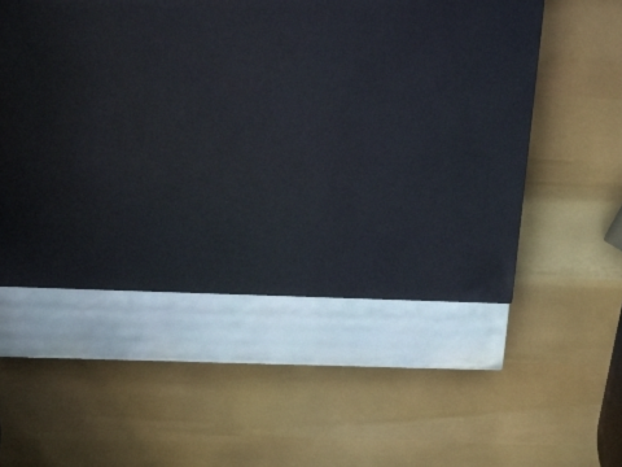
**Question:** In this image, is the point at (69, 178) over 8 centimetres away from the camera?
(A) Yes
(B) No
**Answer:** A

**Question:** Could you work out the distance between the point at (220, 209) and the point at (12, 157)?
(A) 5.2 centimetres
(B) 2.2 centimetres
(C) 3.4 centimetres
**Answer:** A

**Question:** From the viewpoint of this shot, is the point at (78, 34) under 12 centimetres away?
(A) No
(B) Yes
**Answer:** A

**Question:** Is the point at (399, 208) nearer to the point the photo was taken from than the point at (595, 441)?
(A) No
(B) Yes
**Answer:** B

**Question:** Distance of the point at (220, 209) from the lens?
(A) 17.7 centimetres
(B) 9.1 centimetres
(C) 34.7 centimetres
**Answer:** A

